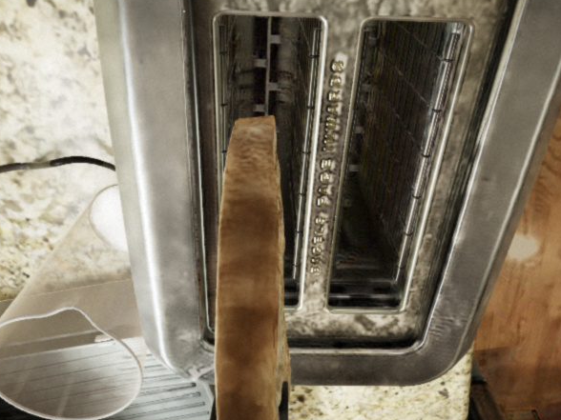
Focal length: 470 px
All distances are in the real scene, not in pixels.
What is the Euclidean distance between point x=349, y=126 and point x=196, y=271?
~98 millimetres

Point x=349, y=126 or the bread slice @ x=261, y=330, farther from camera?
point x=349, y=126

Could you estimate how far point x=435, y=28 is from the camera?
~228 millimetres

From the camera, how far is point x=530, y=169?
~196 millimetres

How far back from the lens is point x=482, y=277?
~223 millimetres

